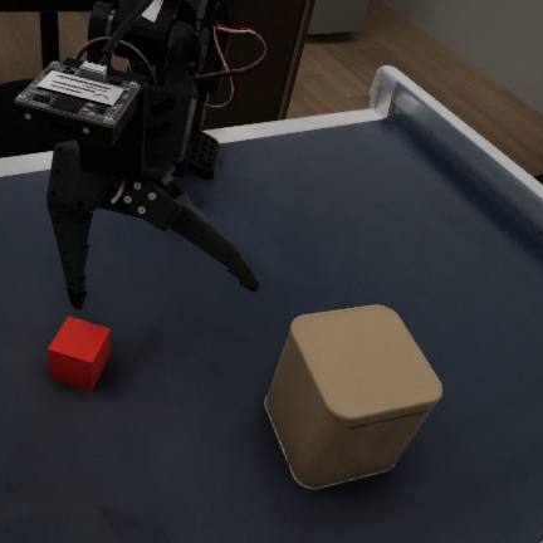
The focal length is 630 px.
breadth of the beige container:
10.7 cm
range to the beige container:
35.5 cm
